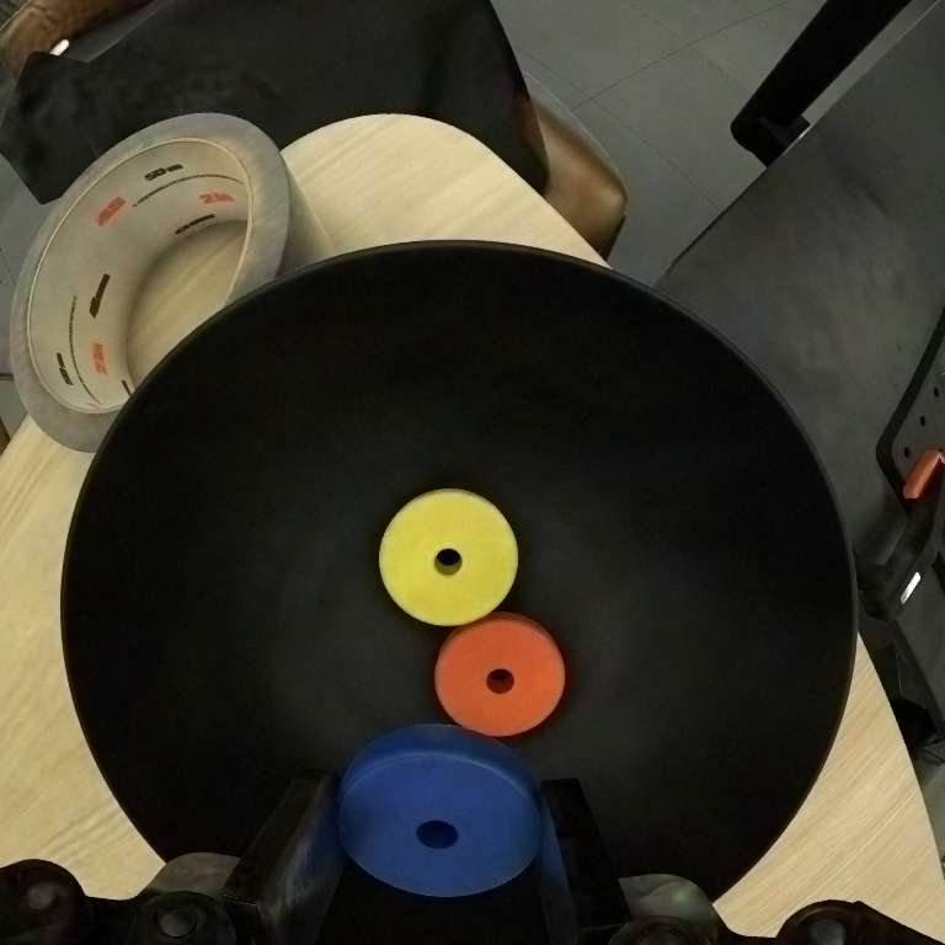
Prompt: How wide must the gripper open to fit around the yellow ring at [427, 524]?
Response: 3.7 centimetres

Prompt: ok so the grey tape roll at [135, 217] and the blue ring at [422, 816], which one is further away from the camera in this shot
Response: the grey tape roll

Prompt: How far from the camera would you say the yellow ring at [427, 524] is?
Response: 12.5 centimetres

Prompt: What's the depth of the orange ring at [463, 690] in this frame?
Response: 12.6 centimetres

